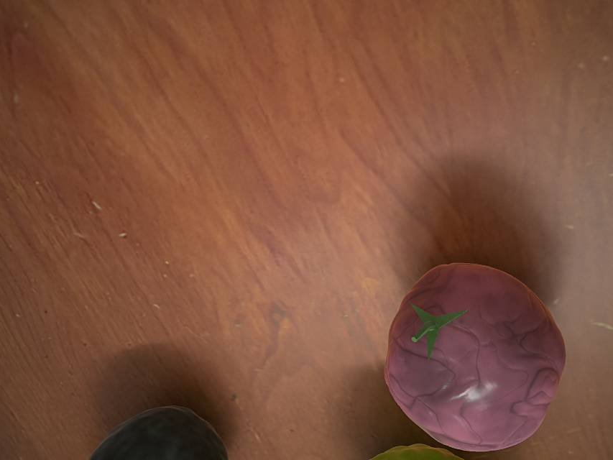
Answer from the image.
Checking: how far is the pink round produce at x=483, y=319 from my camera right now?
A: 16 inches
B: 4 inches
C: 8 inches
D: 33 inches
C
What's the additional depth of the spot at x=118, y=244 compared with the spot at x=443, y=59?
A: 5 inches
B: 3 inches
B
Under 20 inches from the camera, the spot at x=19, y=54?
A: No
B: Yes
B
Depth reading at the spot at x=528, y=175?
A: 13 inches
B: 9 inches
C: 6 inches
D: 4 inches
B
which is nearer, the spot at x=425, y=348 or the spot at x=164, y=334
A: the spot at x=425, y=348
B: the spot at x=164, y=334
A
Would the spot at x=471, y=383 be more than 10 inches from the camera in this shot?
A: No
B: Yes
A
